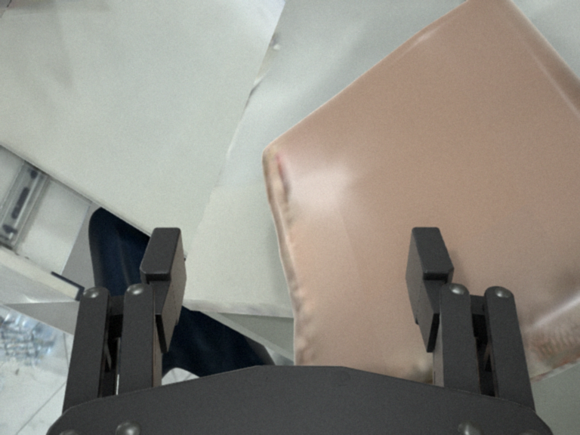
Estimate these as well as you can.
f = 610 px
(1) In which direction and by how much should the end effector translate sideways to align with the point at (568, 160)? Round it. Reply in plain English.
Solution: About 0.09 meters to the right, I think.
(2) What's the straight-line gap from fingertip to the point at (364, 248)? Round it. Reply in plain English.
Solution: It measures 0.06 meters.
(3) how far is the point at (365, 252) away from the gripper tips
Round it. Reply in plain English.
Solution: About 0.06 meters straight-line.
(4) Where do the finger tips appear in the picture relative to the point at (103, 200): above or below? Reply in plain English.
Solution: The finger tips appear below the point at (103, 200) in the picture.
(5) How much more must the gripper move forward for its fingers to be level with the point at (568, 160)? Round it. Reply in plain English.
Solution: It's 0.03 meters.
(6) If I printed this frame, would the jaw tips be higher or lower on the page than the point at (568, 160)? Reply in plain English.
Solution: In the frame, the jaw tips appear lower than the point at (568, 160).
